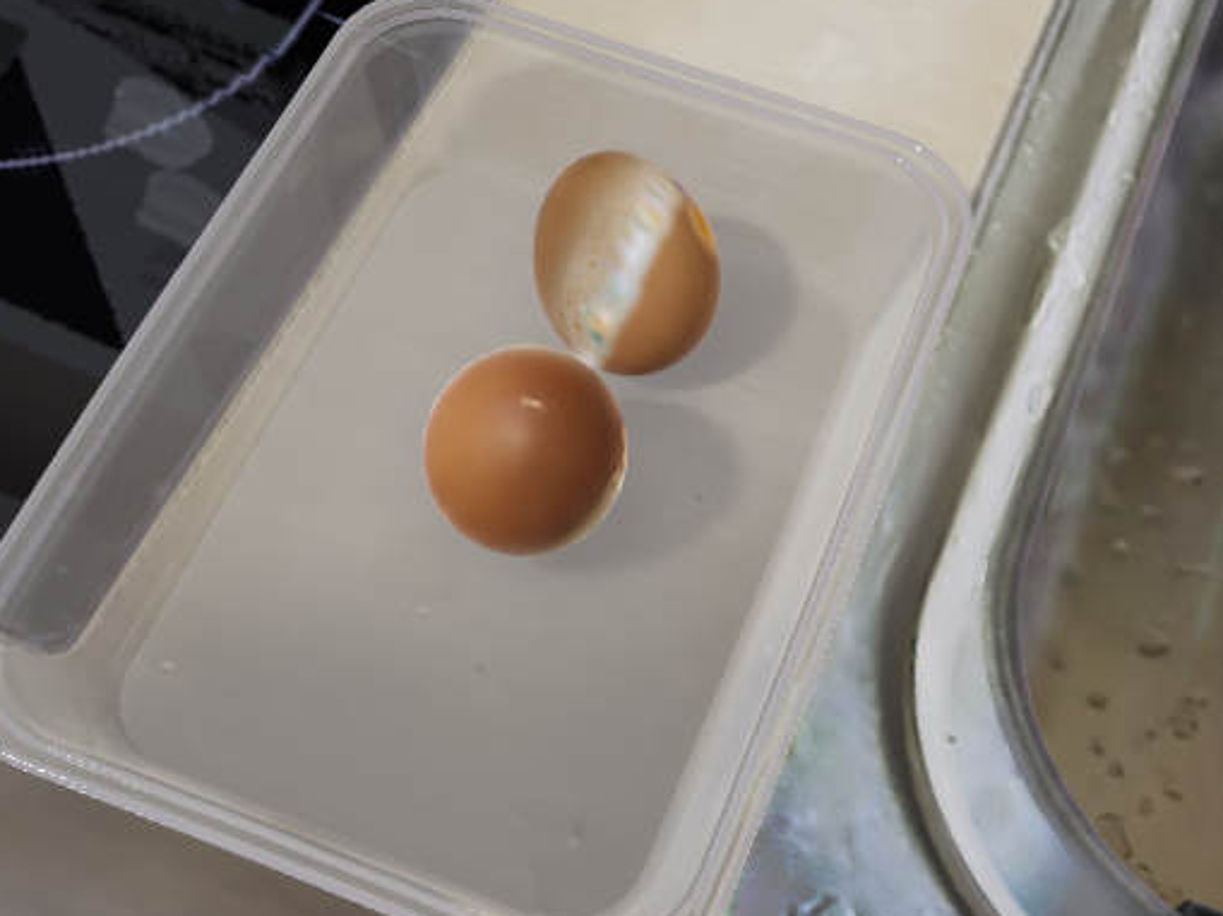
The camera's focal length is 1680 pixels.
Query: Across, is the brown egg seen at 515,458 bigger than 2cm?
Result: yep
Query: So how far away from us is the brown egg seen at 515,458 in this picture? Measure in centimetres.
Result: 33.4
